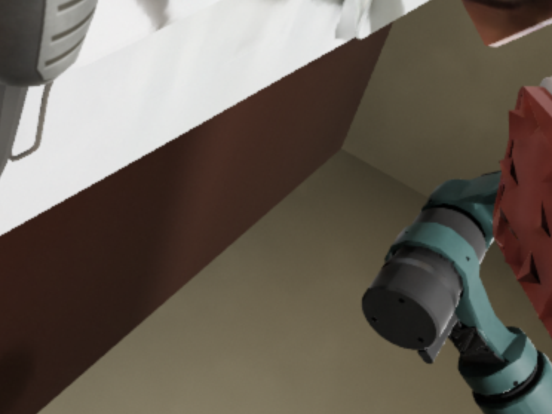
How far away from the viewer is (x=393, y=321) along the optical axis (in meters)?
0.54

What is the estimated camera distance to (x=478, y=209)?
577 mm

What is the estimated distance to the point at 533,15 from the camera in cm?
21.8

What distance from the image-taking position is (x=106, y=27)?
0.907ft

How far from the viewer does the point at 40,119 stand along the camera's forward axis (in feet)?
0.80

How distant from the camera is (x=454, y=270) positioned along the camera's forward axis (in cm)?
54.7

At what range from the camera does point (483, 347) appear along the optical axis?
0.57 m
